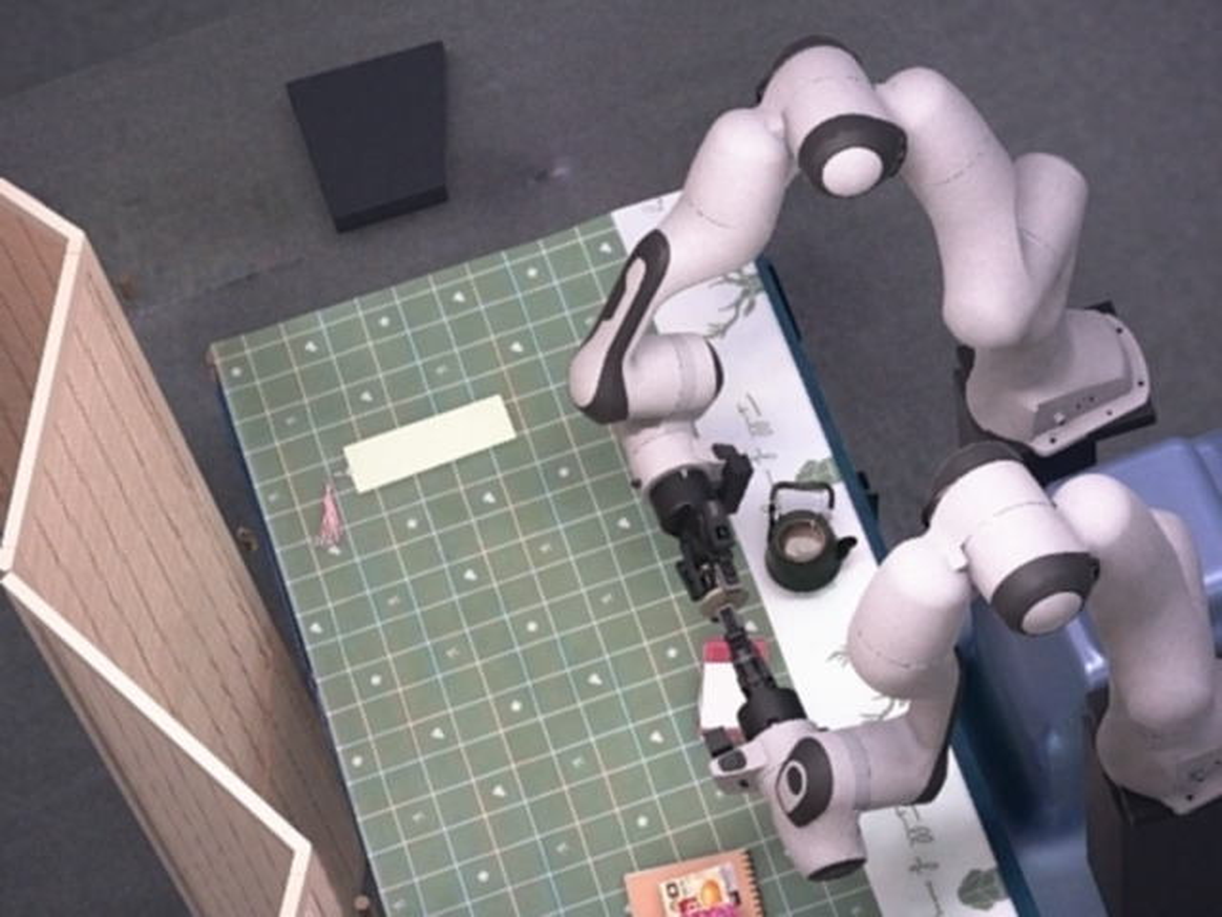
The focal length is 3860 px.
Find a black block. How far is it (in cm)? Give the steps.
Location: (342, 113)
Edge pixels: (311, 158), (448, 120)
Size in pixels = sqrt((448 - 311)**2 + (158 - 120)**2) = 142 px
Actual size ~ 21.9 cm
Depth = focal length * actual size / size in pixels = 3860 * 21.9 / 142 = 595.3 cm
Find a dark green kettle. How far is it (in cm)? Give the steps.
Location: (791, 568)
Edge pixels: (810, 481), (810, 591)
Size in pixels = 591 - 481 = 110 px
Actual size ~ 13.4 cm
Depth = focal length * actual size / size in pixels = 3860 * 13.4 / 110 = 470.2 cm
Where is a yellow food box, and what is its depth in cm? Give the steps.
Location: (676, 895)
Edge pixels: (664, 901), (725, 884)
Size in pixels = sqrt((725 - 664)**2 + (901 - 884)**2) = 63 px
Actual size ~ 7.5 cm
Depth = focal length * actual size / size in pixels = 3860 * 7.5 / 63 = 459.5 cm
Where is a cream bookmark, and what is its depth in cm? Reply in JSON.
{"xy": [430, 434], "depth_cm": 486.1}
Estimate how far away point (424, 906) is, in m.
4.560
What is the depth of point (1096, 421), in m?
4.727
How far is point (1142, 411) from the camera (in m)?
4.729
